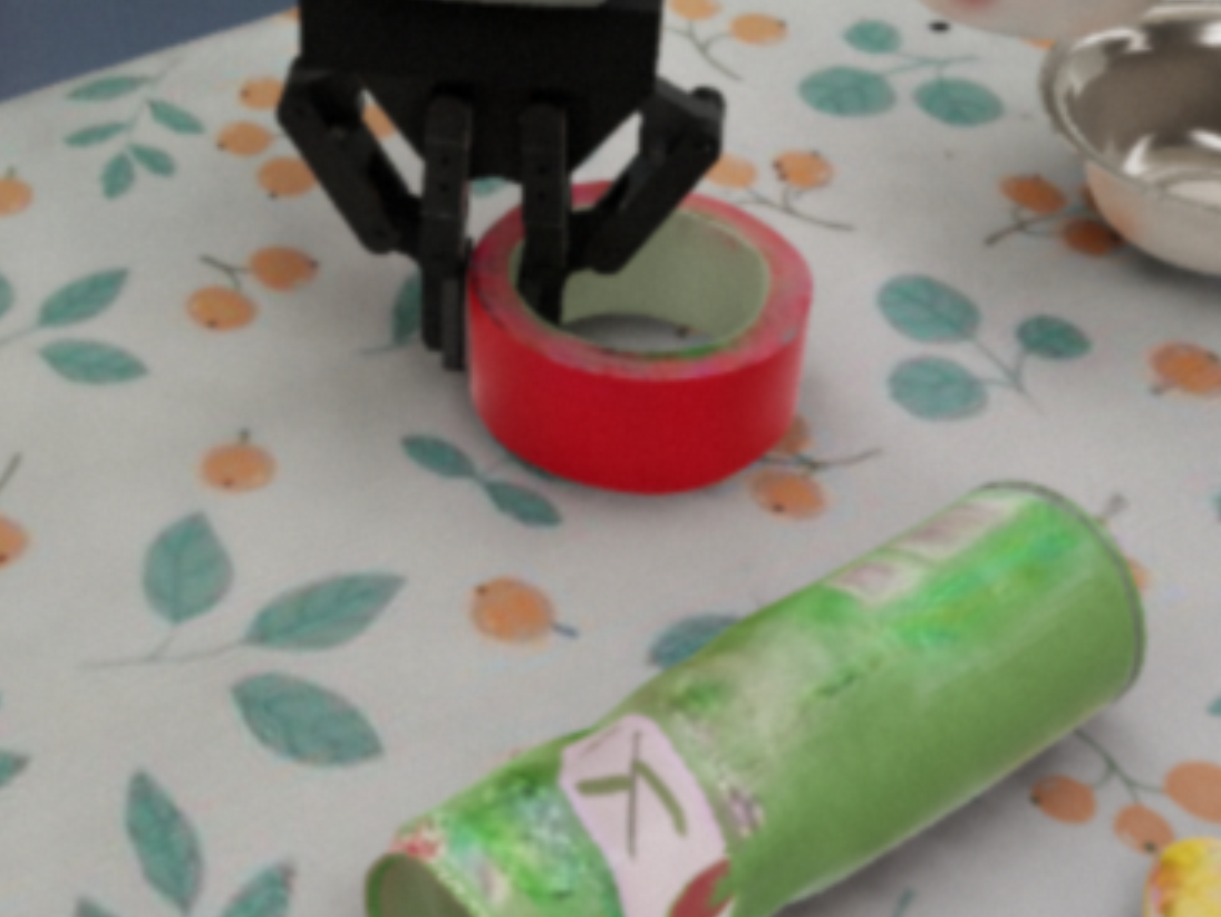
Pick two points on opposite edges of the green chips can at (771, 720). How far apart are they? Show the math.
Real span ~ 6.6 cm
Edge pixels: (719, 633), (860, 866)
Span in pixels = sqrt((860 - 719)**2 + (866 - 633)**2) = 272 px
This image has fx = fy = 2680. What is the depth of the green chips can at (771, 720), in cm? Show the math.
Depth = focal length * real span / span in pixels = 2680 * 6.6 / 272 = 65.0 cm
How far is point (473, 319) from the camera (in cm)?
80.0
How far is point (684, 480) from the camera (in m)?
0.784
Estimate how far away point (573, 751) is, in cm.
63.1
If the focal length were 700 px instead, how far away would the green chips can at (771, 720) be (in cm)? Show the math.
Depth = focal length * real span / span in pixels = 700 * 6.6 / 272 = 17.0 cm
